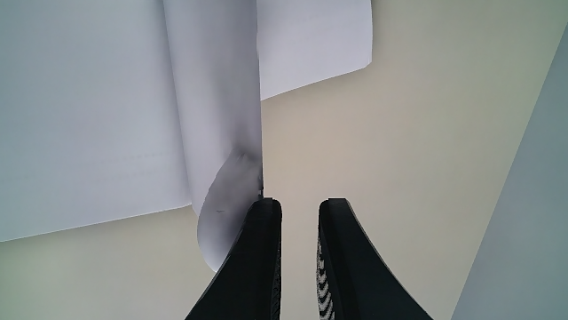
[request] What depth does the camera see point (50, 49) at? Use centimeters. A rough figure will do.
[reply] 14
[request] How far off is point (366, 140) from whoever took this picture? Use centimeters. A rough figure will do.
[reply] 21
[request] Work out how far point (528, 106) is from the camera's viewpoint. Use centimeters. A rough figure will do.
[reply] 24
